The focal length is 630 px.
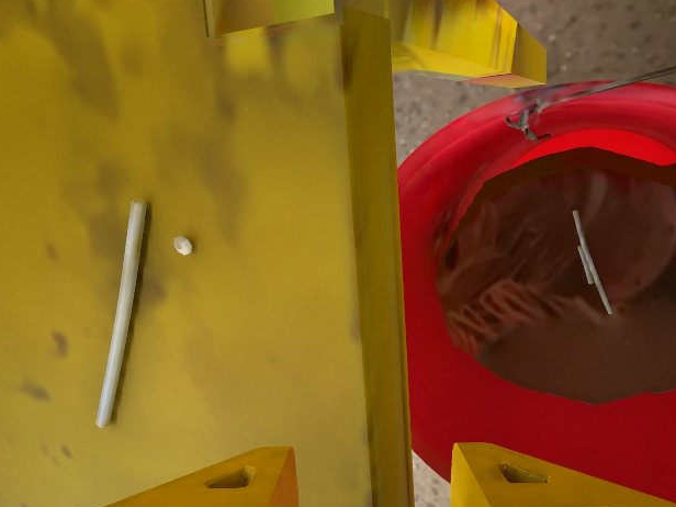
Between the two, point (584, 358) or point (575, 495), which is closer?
point (575, 495)

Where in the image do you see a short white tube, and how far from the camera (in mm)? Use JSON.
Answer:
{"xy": [105, 402], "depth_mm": 160}

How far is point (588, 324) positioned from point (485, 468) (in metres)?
0.410

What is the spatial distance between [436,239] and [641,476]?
0.215 meters

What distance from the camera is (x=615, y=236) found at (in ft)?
1.441

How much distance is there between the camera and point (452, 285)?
1.585 ft

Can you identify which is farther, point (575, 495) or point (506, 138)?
point (506, 138)

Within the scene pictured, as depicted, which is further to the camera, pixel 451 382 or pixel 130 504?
pixel 451 382

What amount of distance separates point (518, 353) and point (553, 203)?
0.379ft

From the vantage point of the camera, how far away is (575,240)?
44.8 centimetres

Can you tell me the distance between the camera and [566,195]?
44.7 cm

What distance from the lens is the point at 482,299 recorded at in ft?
1.562

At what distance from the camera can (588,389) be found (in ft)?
1.515

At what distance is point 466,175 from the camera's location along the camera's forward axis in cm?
47.4

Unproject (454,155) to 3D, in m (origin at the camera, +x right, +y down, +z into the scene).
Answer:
(0.073, -0.062, 0.393)

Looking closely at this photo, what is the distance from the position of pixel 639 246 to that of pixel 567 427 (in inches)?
5.64

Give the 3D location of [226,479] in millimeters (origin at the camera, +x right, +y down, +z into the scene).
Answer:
(-14, 29, 80)

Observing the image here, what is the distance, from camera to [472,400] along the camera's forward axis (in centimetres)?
46.8
